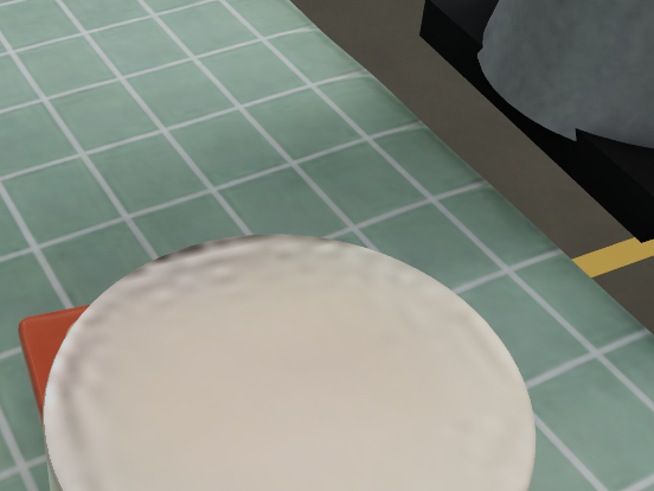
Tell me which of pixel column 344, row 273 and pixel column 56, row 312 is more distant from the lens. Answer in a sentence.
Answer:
In this photo, of pixel column 344, row 273 and pixel column 56, row 312, the more distant one is pixel column 56, row 312.
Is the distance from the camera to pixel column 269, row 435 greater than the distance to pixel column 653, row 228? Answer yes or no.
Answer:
No
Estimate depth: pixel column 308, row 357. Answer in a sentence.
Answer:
Pixel column 308, row 357 lies at roughly 15 centimeters from the camera.
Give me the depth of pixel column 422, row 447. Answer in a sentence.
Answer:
Pixel column 422, row 447 is at a depth of 14 centimeters.
